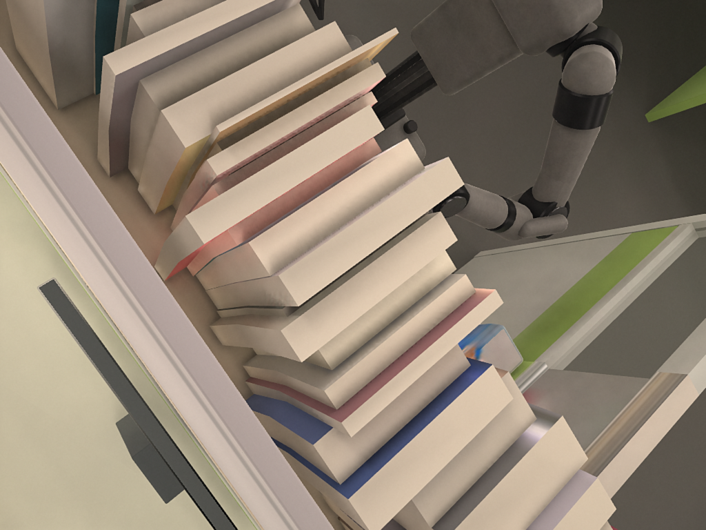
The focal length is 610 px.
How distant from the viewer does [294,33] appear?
1.653 feet

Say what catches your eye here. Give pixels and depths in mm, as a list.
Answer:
- book (377, 477): 476 mm

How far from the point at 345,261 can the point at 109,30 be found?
290 mm

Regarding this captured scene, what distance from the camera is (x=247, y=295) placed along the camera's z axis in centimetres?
53.9

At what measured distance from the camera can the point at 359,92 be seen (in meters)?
0.502

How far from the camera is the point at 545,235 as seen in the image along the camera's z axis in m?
1.165

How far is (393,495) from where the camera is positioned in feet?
1.574

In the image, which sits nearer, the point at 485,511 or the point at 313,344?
the point at 313,344

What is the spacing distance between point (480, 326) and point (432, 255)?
0.881 meters

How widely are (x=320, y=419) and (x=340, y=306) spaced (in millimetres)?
99

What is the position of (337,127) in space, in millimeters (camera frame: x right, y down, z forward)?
(-12, -107, 478)

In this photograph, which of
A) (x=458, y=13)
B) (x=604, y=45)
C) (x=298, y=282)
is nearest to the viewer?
(x=298, y=282)

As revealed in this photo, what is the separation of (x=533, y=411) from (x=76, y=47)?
20.86 inches

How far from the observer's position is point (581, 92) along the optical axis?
38.67 inches

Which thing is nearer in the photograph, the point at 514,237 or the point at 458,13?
the point at 514,237

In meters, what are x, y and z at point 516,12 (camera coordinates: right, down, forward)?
(0.282, -0.437, 1.063)

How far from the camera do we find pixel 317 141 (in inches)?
18.49

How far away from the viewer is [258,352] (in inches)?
26.55
